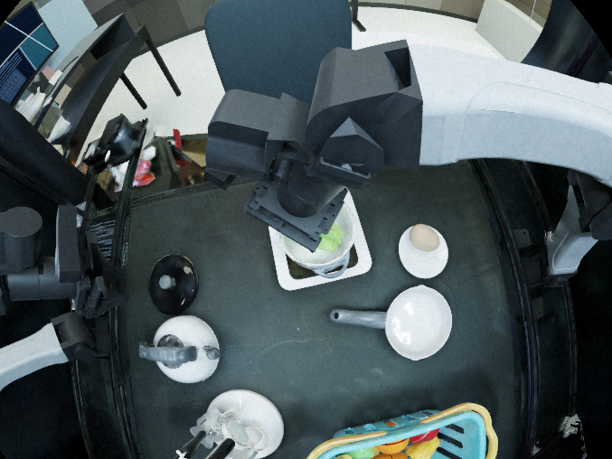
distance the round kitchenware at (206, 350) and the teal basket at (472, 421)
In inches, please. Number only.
15.8

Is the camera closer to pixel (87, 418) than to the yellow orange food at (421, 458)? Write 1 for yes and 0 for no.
0

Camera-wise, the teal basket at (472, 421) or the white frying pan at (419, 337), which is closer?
teal basket

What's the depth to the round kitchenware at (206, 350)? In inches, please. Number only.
12.8

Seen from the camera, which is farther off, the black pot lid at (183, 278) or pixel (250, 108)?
black pot lid at (183, 278)

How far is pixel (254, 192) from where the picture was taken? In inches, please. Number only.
11.4

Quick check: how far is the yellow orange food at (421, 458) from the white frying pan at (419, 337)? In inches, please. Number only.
8.5

